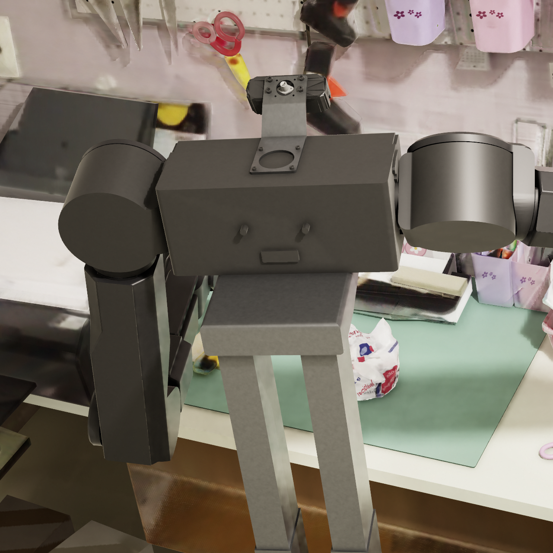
Question: Estimate the camera's range to the beige box at 409,273. Give it in metres.
Answer: It's 2.60m away.

Question: Estimate the camera's range to point 316,454. Give it in metres.
Answer: It's 2.38m away.

Question: Estimate the camera's range to point 276,459. Give it in metres.
Answer: It's 1.89m away.

Question: Estimate the camera's range to point 103,31. Give it in metres.
Answer: It's 2.77m away.

Question: Estimate the camera's range to point 468,444. Give it in metres.
Answer: It's 2.35m away.

Question: Estimate the camera's range to point 302,152. Give it in metres.
Answer: It's 1.81m away.

Question: what is distance of point 236,277 to the camera
Give it in metres.
Answer: Approximately 1.83m.

